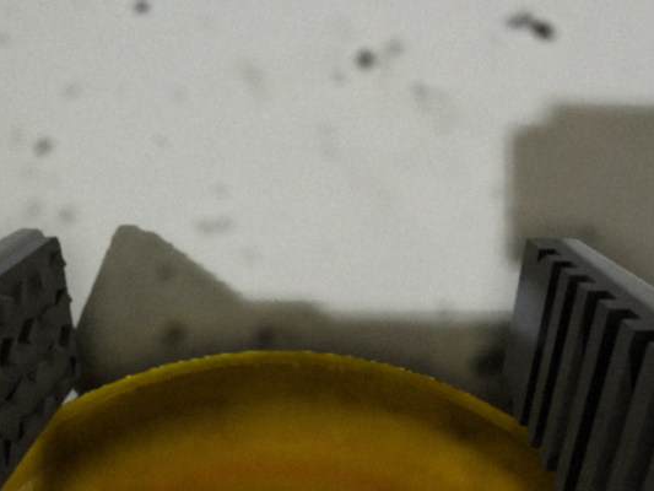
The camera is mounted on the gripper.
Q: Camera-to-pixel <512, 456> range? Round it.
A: 7 cm
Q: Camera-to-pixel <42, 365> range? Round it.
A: 6 cm
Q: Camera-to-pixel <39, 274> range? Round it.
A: 6 cm
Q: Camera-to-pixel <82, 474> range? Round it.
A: 7 cm
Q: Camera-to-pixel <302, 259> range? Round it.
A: 8 cm
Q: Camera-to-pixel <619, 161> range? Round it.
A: 9 cm
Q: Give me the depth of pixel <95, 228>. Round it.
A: 8 cm
